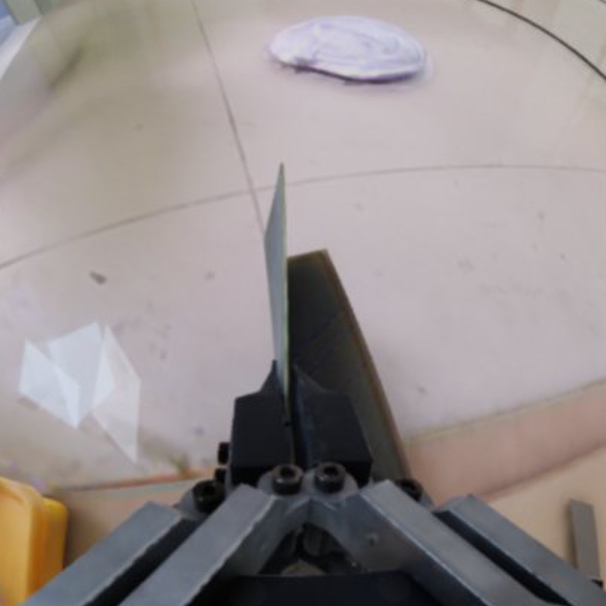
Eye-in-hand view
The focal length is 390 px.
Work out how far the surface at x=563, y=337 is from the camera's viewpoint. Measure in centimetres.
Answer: Estimated at 25.0 cm.
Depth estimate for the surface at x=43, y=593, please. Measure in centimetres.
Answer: 2.7 cm, roughly.
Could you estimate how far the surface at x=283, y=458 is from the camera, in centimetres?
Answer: 6.9 cm, roughly.
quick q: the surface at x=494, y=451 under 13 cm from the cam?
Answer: No.
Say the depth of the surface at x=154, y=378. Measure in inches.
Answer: 9.0 in from the camera.
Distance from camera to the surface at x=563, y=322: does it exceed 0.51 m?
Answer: No.
